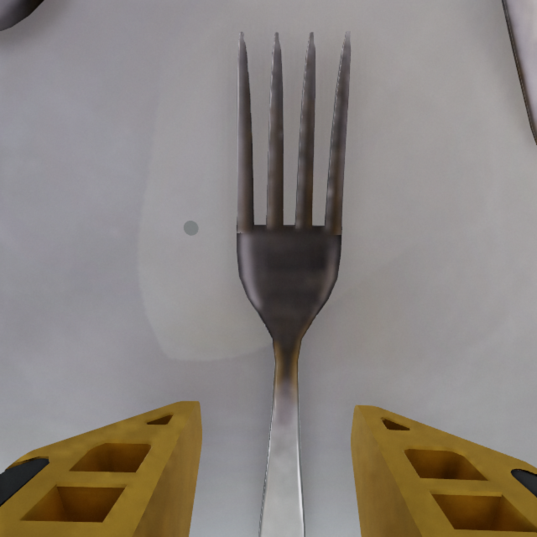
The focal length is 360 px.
Query: Would you say the surface at x=230, y=113 is less than 200 millimetres from the gripper's fingertips? True or false?
Result: true
Query: Say how the jaws should travel, in their own frame, to arrive at the surface at x=159, y=196.
Result: left: 31 millimetres, up: 49 millimetres, forward: 25 millimetres
Query: What's the left/right, up/down, in/out move that gets the jaws onto the surface at x=471, y=254?
Result: right: 50 millimetres, up: 36 millimetres, forward: 21 millimetres
